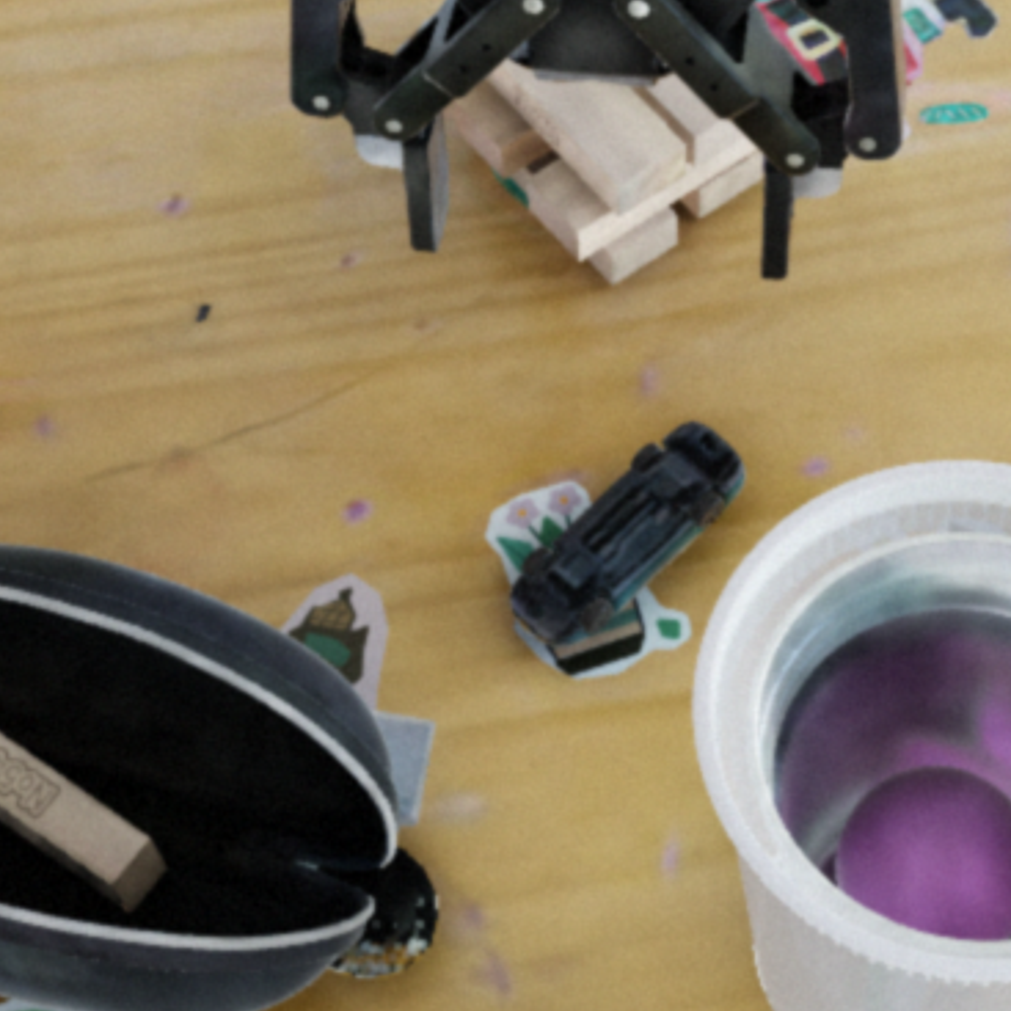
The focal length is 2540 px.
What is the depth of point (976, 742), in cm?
62.8
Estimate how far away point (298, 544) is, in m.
0.70
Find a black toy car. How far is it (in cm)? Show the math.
Location: (654, 491)
Edge pixels: (526, 630), (724, 438)
Span in the image = sqrt((724 - 526)^2 + (630 - 438)^2) = 276 px
Real span: about 7.6 cm
Depth = focal length * real span / span in the image = 2540 * 7.6 / 276 = 69.9 cm
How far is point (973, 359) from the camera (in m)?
0.74
